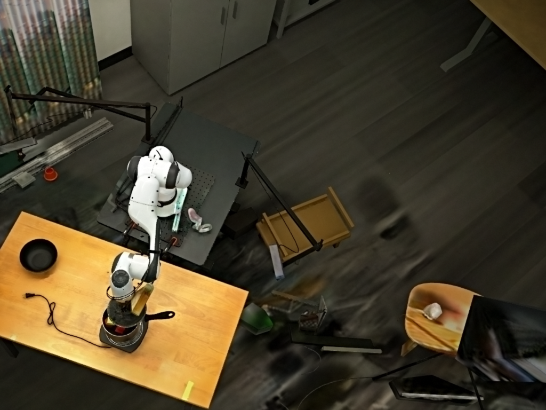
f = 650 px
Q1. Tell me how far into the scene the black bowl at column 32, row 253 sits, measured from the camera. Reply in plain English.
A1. The camera sees the black bowl at column 32, row 253 at a depth of 3.12 m.

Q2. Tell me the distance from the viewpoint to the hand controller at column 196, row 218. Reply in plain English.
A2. From the viewpoint of this photo, the hand controller at column 196, row 218 is 3.31 m away.

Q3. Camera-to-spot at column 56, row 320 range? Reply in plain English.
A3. In camera coordinates, the spot at column 56, row 320 has a depth of 3.01 m.

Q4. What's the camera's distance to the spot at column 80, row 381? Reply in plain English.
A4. The spot at column 80, row 381 is at a depth of 3.60 m.

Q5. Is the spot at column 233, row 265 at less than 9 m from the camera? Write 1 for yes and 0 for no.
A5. 1

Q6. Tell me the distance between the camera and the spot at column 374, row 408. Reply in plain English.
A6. The spot at column 374, row 408 is at a depth of 3.81 m.

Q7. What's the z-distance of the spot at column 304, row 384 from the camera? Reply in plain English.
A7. Along the camera's viewing axis, the spot at column 304, row 384 is 3.80 m out.

